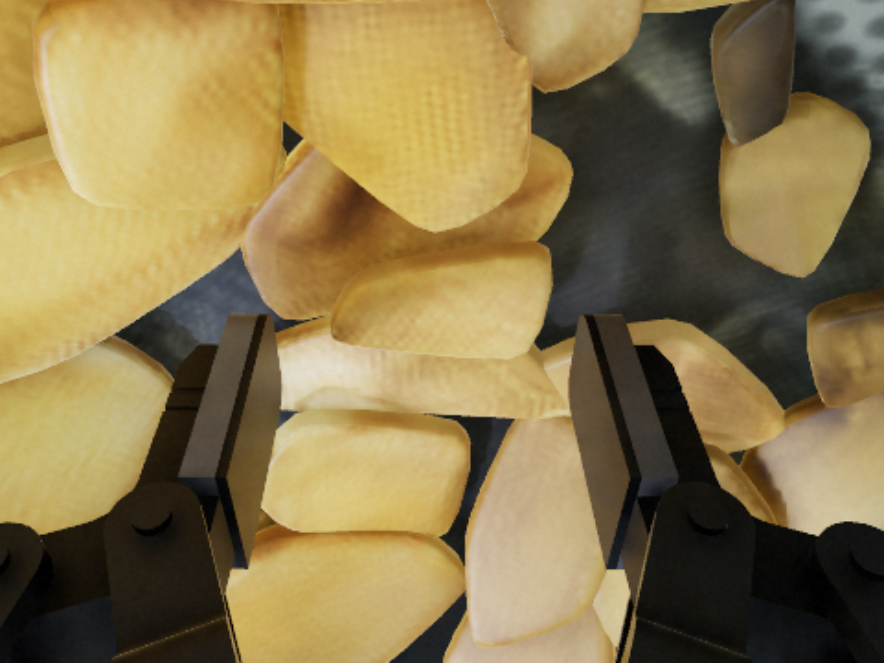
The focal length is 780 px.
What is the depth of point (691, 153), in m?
0.134
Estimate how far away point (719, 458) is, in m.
0.158
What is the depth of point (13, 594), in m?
0.091
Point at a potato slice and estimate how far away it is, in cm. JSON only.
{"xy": [113, 123], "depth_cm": 10.4}
